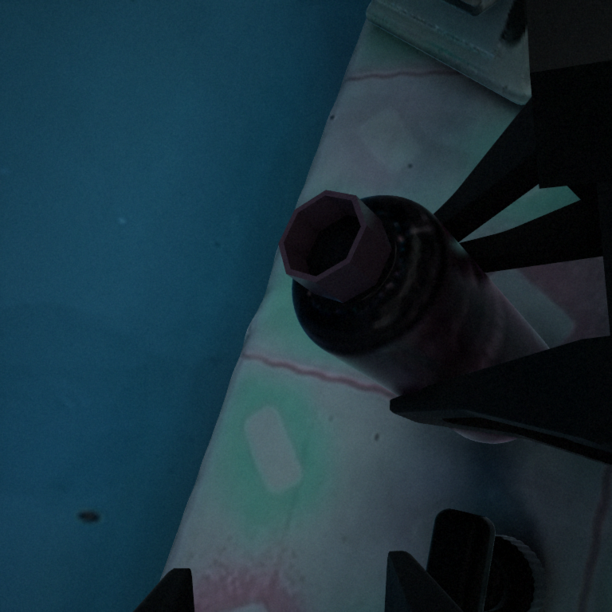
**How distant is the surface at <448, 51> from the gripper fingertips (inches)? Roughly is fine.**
Approximately 11 inches.

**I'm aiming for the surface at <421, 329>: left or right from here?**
Right, that's it.

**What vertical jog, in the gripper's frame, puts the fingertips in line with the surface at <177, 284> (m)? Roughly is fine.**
Go 0.04 metres down.

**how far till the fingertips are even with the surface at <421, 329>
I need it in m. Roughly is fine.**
0.07 metres in the pointing direction.

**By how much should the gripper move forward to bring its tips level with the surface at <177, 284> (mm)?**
Estimated 240 millimetres.

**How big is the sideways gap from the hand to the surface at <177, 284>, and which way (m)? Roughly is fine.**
Maybe 0.06 metres to the left.

